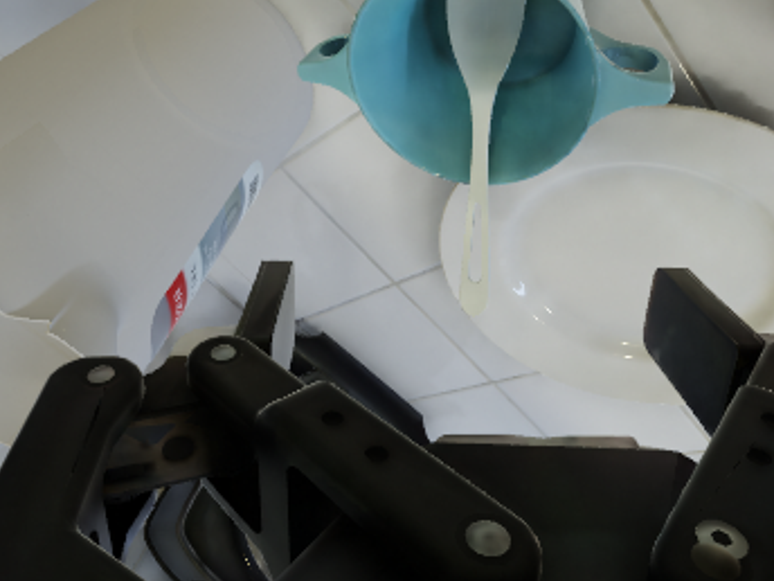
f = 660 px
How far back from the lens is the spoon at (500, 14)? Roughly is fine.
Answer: 28 cm
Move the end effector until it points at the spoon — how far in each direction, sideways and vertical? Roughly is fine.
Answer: 3 cm right, 5 cm up
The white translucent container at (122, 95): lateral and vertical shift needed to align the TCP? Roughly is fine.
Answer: 12 cm left, 3 cm up
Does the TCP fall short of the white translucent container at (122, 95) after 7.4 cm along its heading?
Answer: Yes
